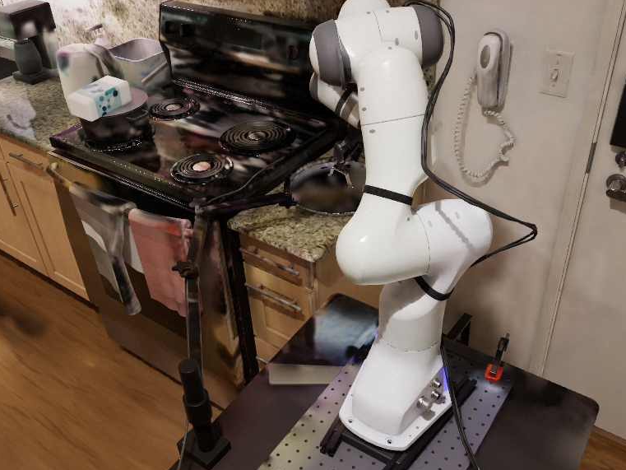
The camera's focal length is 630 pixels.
How far into the scene is the white telephone handset @ [484, 94], counting from the camera?
Its depth is about 1.64 m.

I'd like to know which is nearer the camera: the grey dish towel @ [119, 240] or the black coffee maker @ [27, 53].
The grey dish towel is closer to the camera.

Need the closer of the light switch @ [550, 87] and the black pot @ [123, 123] to the camera.
Going with the light switch.

I'd like the distance from the camera to point [605, 250].
That's 1.74 m.

Estimate the distance from the camera to the white coiled telephone cable @ [501, 155].
1.75 m.

What is the depth value of point [617, 285]?
Looks like 1.77 m.

